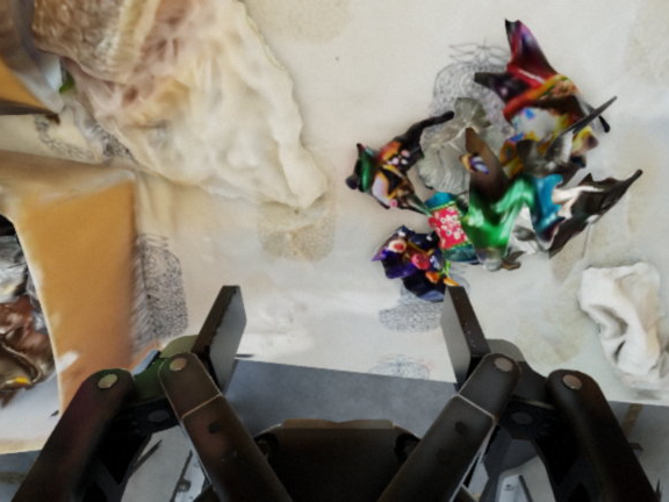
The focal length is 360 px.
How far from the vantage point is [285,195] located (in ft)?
1.164

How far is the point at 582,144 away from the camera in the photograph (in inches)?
12.04

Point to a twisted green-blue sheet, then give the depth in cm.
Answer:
(488,207), 32.6 cm

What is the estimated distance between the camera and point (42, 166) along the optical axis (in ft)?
1.037

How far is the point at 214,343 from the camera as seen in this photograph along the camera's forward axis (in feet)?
0.412

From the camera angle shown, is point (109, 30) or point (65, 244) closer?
point (109, 30)

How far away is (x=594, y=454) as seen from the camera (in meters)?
0.086

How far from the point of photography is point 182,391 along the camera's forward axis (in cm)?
10.6

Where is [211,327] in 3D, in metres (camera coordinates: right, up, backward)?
(-0.043, -0.027, -0.132)

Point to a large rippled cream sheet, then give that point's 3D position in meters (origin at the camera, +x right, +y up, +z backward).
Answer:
(192,112), at (-0.125, 0.124, -0.331)

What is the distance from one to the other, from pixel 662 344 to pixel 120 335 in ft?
1.961

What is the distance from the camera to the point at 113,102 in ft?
1.025

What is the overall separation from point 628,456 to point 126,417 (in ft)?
0.445

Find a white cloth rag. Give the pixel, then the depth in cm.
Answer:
[631,345], 41.6 cm

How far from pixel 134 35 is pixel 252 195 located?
0.515 feet

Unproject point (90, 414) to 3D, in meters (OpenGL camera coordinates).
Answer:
(-0.065, -0.044, -0.101)

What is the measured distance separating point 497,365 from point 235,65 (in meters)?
0.304

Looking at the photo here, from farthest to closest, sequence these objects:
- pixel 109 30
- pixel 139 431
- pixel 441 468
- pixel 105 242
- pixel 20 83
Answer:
1. pixel 105 242
2. pixel 20 83
3. pixel 109 30
4. pixel 139 431
5. pixel 441 468

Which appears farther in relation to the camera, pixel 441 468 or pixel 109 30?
pixel 109 30

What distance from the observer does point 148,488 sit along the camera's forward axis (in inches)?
17.11
